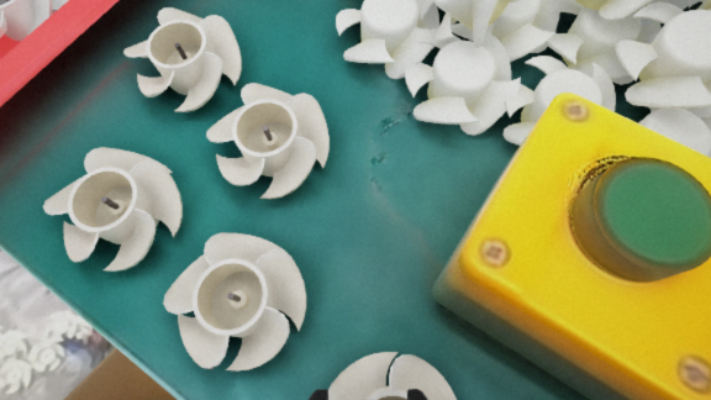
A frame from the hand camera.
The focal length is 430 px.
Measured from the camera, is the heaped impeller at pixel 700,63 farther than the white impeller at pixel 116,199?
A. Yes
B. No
B. No
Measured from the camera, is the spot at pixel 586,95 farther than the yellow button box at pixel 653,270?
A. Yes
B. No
A. Yes
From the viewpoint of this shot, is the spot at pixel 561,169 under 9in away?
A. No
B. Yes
B. Yes
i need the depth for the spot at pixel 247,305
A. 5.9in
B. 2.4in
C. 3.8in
A. 5.9in
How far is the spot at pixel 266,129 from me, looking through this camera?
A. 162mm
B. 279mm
A. 162mm
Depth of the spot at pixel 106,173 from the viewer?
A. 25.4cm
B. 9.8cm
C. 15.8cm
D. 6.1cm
C. 15.8cm
